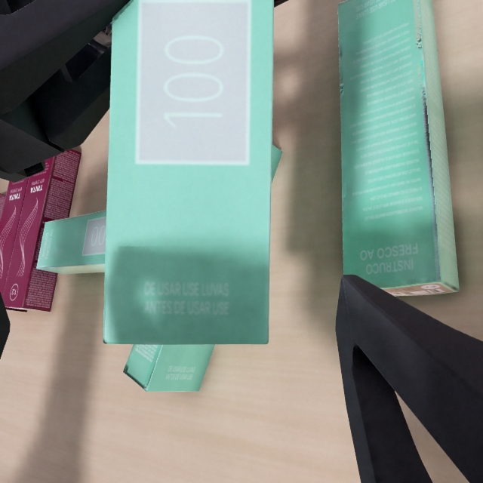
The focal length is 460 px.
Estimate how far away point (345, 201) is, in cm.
24.5
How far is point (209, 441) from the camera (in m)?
0.303
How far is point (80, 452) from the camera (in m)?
0.384
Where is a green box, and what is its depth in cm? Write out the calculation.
Pixel: (393, 241)
Edge pixels: (341, 149), (446, 145)
Span in pixels = sqrt((446 - 341)^2 + (149 - 145)^2) = 105 px
True span ≈ 5.4 cm
Depth = focal length * true span / span in pixels = 460 * 5.4 / 105 = 23.7 cm
